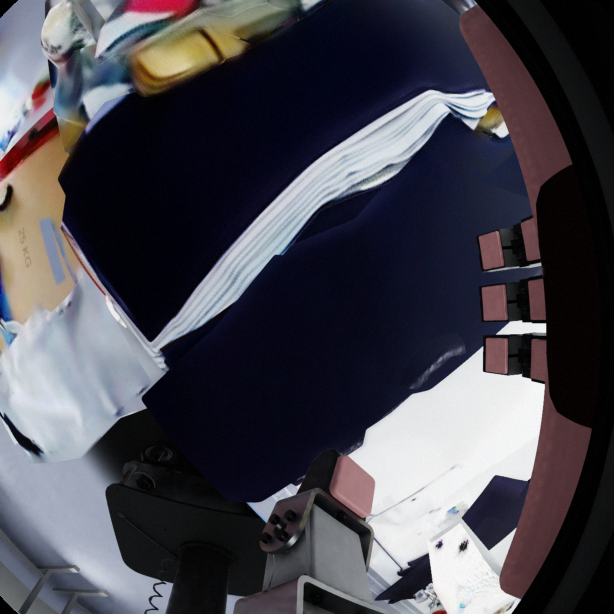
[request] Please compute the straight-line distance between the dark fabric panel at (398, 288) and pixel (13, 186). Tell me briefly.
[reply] Estimated: 34.7 inches.
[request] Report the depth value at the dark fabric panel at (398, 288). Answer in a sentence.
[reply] I'd estimate 12.4 inches.
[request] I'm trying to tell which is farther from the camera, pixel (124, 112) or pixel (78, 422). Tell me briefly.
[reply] Farther: pixel (78, 422)
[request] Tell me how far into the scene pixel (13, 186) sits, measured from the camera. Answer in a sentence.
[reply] I'd estimate 16.0 inches.
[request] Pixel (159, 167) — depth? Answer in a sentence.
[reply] The depth is 10.2 inches.
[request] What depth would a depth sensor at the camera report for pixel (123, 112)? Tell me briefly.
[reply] Depth: 9.3 inches.
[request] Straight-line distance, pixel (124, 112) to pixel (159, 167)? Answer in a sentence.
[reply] They're about 3.7 inches apart.
